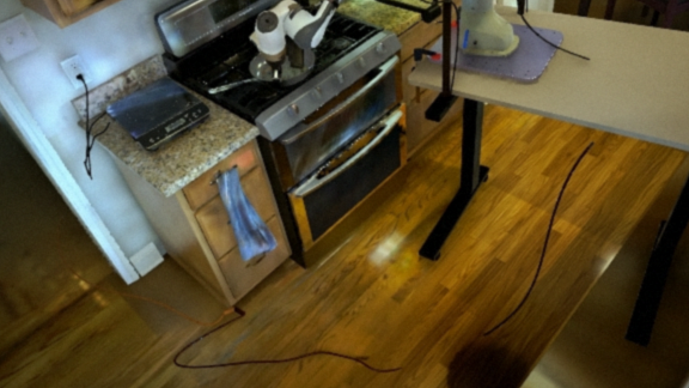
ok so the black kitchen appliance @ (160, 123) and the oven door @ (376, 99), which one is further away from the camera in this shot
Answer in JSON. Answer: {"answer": "oven door"}
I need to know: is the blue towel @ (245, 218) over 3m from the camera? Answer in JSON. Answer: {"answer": false}
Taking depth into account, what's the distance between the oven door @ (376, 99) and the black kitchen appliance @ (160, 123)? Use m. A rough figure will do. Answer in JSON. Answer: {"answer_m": 0.9}
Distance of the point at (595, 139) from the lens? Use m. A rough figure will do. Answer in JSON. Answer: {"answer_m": 3.0}
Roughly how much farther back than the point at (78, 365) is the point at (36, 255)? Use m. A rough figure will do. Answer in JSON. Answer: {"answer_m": 0.5}
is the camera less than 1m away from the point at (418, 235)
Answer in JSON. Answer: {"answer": false}
